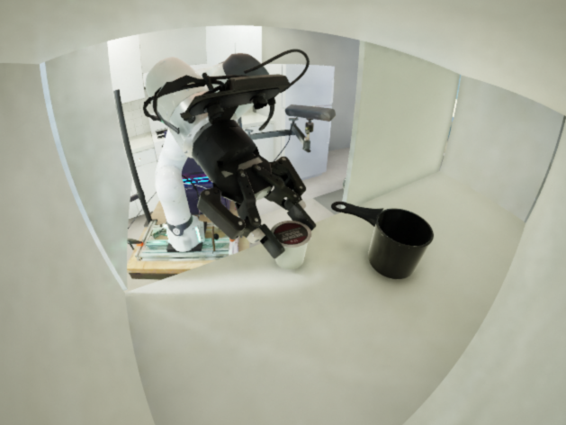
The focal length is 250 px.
point (83, 381) ↔ the black scoop near (404, 246) distance (centimeters) ... 30.1
nearer item, point (186, 205) vs the black scoop near (404, 246) ... black scoop near (404, 246)
distant one of point (281, 370), point (412, 95) ... point (412, 95)
depth offset point (399, 313) relative to point (83, 381) (centimeters) ... 15.7
